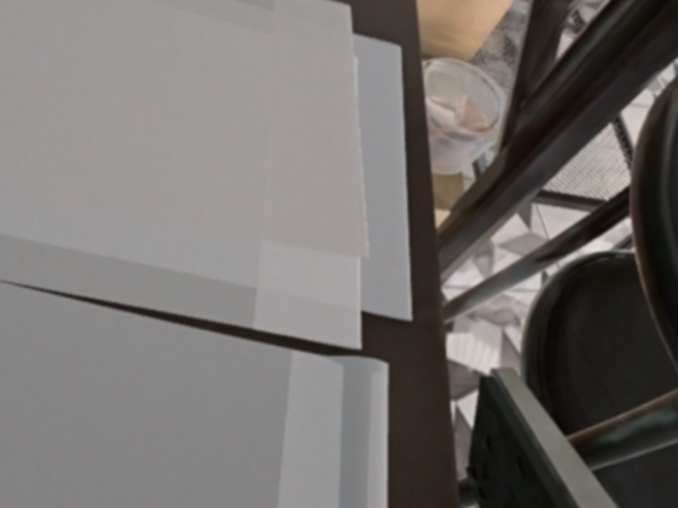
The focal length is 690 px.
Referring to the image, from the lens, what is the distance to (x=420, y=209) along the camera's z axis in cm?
28.1

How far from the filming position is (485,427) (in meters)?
0.122

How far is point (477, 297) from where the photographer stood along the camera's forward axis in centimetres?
97.5

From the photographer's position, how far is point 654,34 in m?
0.683

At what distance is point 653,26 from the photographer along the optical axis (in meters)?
0.672

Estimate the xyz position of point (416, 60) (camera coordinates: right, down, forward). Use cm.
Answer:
(3.5, -9.2, 32.4)

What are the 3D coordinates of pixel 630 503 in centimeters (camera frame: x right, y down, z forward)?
(23.7, 20.3, 63.9)

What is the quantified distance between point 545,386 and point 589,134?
310 millimetres

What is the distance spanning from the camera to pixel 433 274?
0.877 feet

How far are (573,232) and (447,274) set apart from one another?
0.326 meters

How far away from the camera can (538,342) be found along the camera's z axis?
70.4 centimetres

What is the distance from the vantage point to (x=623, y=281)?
761mm

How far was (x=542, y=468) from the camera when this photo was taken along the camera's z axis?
0.104 m

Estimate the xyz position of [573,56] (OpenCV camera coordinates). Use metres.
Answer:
(0.267, -0.234, 0.822)
